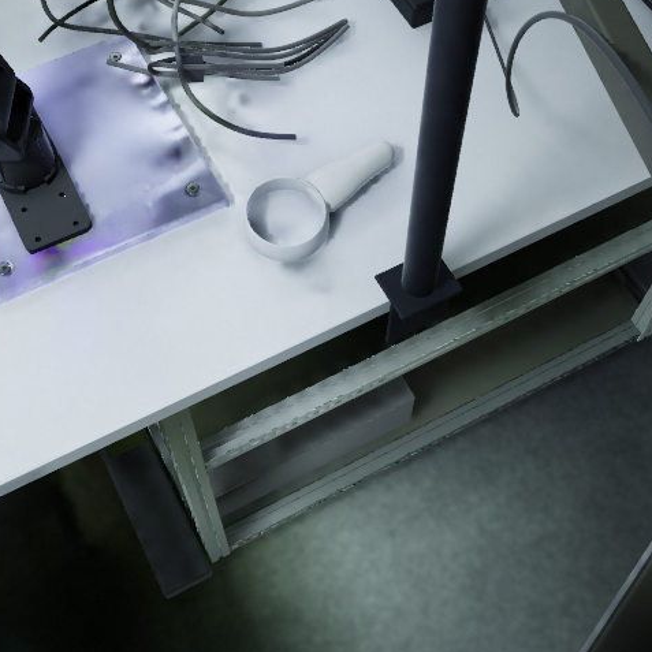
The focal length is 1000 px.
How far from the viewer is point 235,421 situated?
4.099 ft

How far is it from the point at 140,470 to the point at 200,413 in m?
0.374

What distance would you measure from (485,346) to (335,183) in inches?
30.48

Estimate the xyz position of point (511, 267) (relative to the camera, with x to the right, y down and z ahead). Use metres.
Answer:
(0.250, -0.079, 1.354)

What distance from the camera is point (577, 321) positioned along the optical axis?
1.740m

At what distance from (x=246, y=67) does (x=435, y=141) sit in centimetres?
38.8

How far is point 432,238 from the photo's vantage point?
0.884 meters

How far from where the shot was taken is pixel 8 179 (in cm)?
100.1

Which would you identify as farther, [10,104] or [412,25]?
[412,25]

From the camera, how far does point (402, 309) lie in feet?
3.200

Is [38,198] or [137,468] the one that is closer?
[38,198]

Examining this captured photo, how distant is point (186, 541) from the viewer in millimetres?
1532

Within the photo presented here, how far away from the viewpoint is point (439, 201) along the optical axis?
0.832 m

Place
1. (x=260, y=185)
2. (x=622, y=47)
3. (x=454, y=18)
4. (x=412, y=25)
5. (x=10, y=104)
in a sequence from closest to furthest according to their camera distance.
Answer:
(x=622, y=47) → (x=454, y=18) → (x=10, y=104) → (x=260, y=185) → (x=412, y=25)

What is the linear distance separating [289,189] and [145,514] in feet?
2.335

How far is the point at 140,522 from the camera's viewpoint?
5.067 ft

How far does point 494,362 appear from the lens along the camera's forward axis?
1703 mm

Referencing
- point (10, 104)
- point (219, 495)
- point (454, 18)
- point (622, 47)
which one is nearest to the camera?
point (622, 47)

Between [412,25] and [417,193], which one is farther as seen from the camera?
[412,25]

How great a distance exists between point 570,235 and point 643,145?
946mm

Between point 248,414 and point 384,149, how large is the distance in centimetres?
39.9

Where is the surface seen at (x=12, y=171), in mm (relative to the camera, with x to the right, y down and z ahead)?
(-310, -153, 985)

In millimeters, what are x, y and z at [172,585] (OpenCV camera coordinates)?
(-227, 384, 1502)
